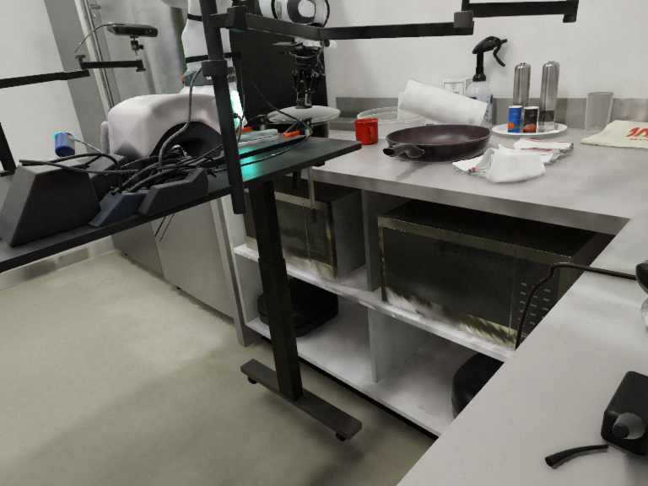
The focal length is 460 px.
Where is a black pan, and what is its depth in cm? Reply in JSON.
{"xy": [451, 137], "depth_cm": 150.4}
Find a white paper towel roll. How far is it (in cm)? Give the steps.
Pixel: (450, 112)
Edge pixels: (403, 93), (482, 119)
Span in pixels = √((482 − 403)² + (119 − 93)²) = 83 px
Real span ≈ 28.1 cm
Distance from the camera = focal length × real span ÷ span in pixels = 460 × 28.1 ÷ 83 = 155.7 cm
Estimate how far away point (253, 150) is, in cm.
107.9
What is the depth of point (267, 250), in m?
1.353
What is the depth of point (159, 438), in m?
1.667
